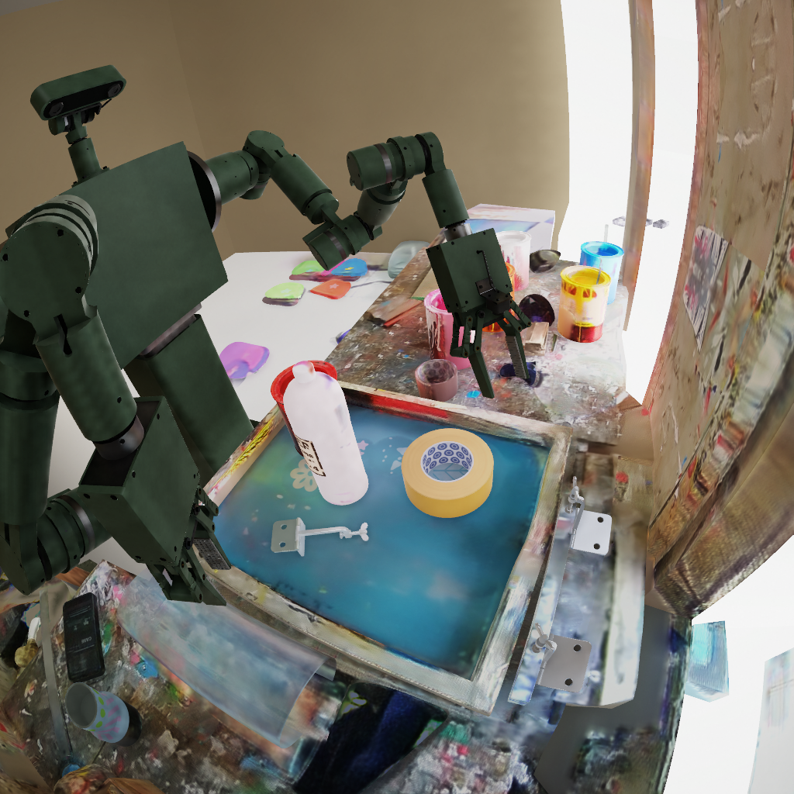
**Ignore everything else; how wide is the yellow tape roll at (478, 461)? Report lengths in metres. Number only.**
0.133

**I'm trying to figure out if the pale block at (537, 341) or the clear plastic sheet roll at (255, 664) is closer to the camera. Which?**
clear plastic sheet roll

**Compute the norm of the vector from the clear plastic sheet roll at (255, 664) to the white plastic bottle at (323, 445). Report lengths in metres. Number only.**
0.294

**From this photo, how wide is the white plastic bottle at (323, 445)? Report lengths in metres. Number only.**
0.078

